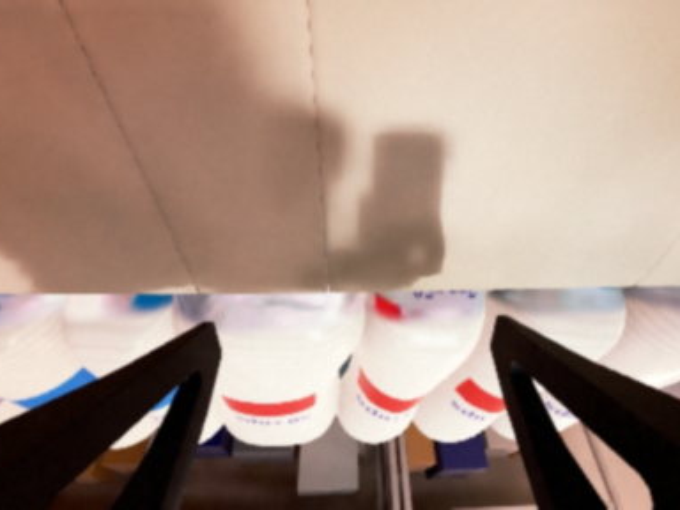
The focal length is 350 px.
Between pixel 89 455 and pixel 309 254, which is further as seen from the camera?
pixel 309 254

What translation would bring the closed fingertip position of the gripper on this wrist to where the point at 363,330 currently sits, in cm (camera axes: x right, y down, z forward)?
(1.0, 2.4, 11.5)

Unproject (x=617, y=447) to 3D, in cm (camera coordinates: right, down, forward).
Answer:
(4.9, 3.4, 5.9)

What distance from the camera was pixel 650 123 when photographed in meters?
0.095

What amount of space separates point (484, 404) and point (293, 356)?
18.6 cm

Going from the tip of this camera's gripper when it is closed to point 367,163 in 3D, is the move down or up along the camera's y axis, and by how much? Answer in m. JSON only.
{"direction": "up", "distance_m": 0.053}

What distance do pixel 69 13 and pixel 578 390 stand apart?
5.31 inches

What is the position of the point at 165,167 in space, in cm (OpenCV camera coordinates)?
(-5.1, -2.6, 10.9)

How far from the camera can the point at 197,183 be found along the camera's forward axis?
11.2 cm

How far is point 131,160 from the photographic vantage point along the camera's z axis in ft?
0.353

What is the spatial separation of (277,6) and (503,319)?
0.100m

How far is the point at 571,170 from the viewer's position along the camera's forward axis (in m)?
0.106

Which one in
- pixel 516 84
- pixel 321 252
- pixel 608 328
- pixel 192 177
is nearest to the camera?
pixel 516 84

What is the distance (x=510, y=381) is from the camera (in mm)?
98

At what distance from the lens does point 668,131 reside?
9.6 cm

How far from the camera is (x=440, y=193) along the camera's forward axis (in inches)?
4.46

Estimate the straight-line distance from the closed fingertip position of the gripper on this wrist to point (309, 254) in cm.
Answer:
3.6

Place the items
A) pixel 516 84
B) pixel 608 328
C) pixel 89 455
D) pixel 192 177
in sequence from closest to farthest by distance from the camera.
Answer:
pixel 89 455 < pixel 516 84 < pixel 192 177 < pixel 608 328

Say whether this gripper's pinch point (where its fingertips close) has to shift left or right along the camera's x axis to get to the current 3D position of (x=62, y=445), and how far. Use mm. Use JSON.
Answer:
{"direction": "left", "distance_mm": 50}

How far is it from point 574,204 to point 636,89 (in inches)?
1.50

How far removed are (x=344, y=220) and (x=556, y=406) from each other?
0.324 m

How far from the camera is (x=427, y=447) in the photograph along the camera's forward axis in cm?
168.7

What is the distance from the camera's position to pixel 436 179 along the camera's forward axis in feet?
0.360

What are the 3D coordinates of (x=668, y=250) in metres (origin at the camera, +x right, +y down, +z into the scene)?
(0.131, -0.002, 0.130)

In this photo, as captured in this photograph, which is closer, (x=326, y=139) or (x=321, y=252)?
(x=326, y=139)
